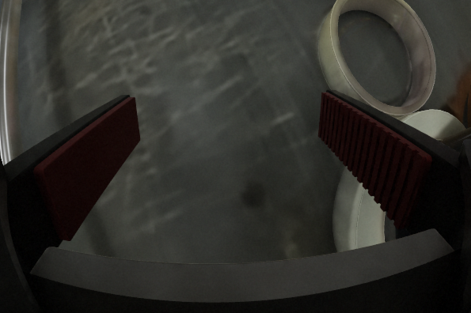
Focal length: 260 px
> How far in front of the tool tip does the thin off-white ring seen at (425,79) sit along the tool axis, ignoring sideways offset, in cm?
Approximately 2.4 cm.
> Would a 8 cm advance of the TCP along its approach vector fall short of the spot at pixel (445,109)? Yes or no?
No
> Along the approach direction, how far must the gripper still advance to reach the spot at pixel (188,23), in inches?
I'd say 2.3 in.
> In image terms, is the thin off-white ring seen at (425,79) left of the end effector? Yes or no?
No
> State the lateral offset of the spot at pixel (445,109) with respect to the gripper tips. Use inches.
From here, 7.3 in to the right.
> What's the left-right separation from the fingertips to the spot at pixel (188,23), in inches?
1.0 in to the left or so.
